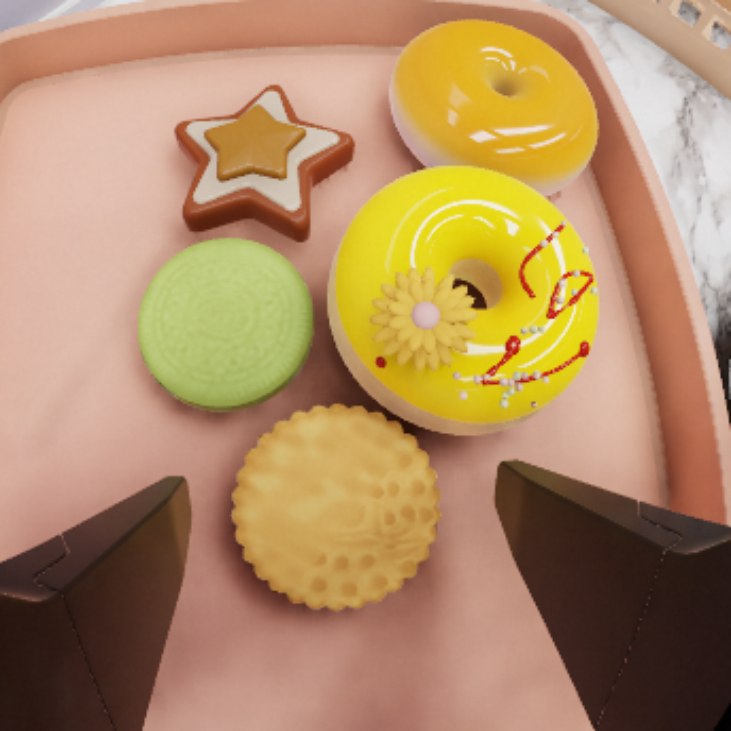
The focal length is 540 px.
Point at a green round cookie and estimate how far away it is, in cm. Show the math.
Location: (228, 328)
Edges: (138, 325), (313, 325)
Apparent size = 313 - 138 = 175 px
Real size ≈ 4.5 cm
Distance = focal length * real size / apparent size = 540 * 4.5 / 175 = 13.9 cm
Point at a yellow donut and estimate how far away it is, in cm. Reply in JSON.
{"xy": [538, 349], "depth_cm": 10.8}
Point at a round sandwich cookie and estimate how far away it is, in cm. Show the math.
Location: (368, 489)
Edges: (237, 524), (437, 488)
Apparent size = sqrt((437 - 237)^2 + (524 - 488)^2) = 203 px
Real size ≈ 4.5 cm
Distance = focal length * real size / apparent size = 540 * 4.5 / 203 = 12.0 cm
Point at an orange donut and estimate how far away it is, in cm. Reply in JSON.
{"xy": [515, 75], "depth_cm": 14.0}
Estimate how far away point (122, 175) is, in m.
0.153
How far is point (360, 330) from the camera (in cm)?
11.3
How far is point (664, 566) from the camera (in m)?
0.055
